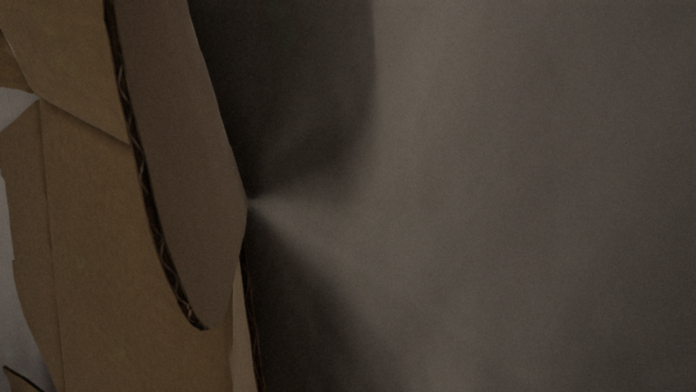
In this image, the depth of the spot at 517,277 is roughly seventy-one millimetres.
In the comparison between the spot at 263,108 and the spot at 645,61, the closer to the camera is the spot at 645,61.
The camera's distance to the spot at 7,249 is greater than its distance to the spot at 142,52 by one hundred eighty-five millimetres.
